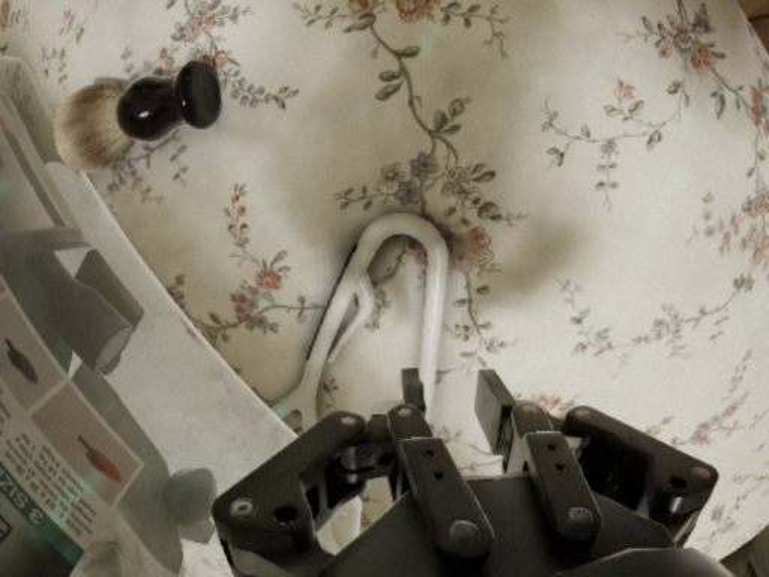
For the fingers to line up with the shaving brush, the hand should shift 6.6 in left.
Before approaching the spot at pixel x=388, y=193, the arm must first move 1.0 in left and 3.4 in up.
Depth-wise, along the approach, the shaving brush lies in front of the fingers by 0.5 in.
In the comparison of the spot at pixel x=445, y=380 and the spot at pixel x=651, y=248, the gripper's nearest is the spot at pixel x=445, y=380.
The gap between the jaw tips and the clothing hanger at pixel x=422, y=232 is about 2.9 in.
For the arm to point straight at the shaving brush, its up/down shift in the gripper's own frame is 5.2 in up.
Only counting the approach direction, the spot at pixel x=388, y=193 is forward of the fingertip plane by 1.3 in.
